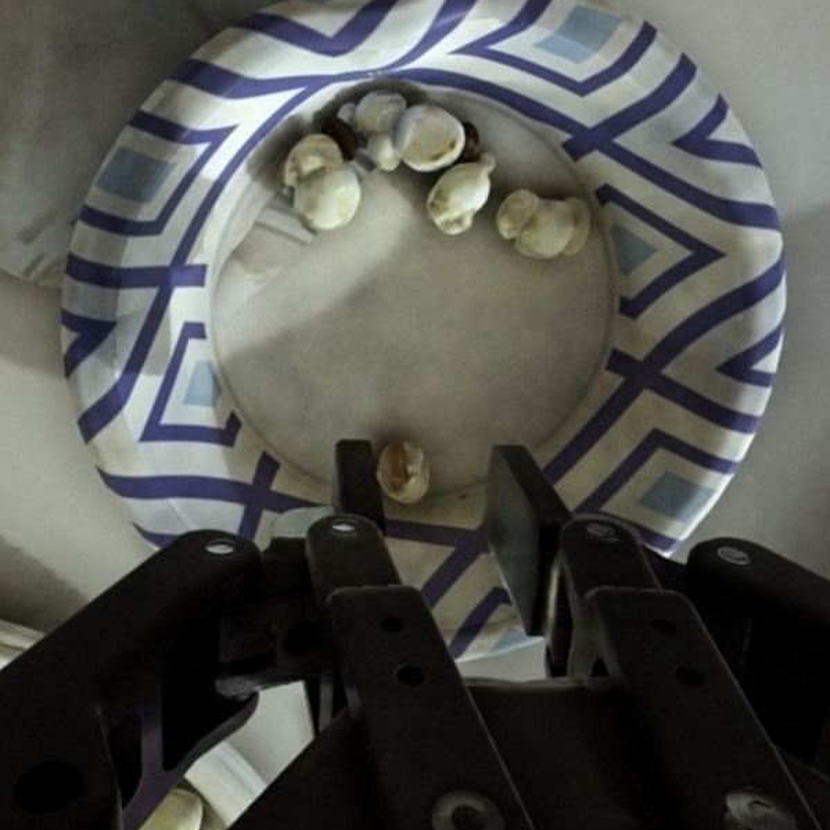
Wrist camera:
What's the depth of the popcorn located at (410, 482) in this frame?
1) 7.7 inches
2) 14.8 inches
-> 1)
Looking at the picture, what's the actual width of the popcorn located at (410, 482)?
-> 0.5 inches
